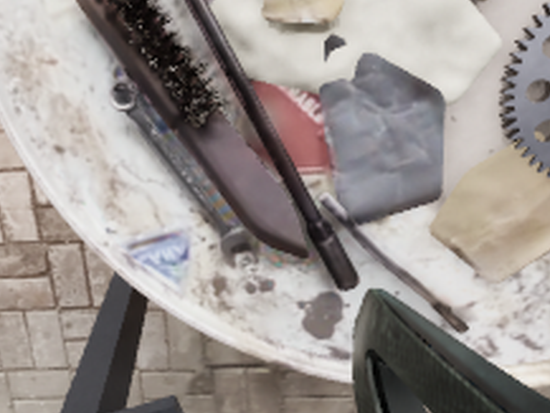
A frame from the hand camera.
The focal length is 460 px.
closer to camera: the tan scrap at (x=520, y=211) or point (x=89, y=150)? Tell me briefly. The nearer one is point (x=89, y=150).
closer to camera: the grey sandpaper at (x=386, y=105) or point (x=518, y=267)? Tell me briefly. The nearer one is the grey sandpaper at (x=386, y=105).
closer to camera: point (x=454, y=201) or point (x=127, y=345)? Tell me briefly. The nearer one is point (x=454, y=201).
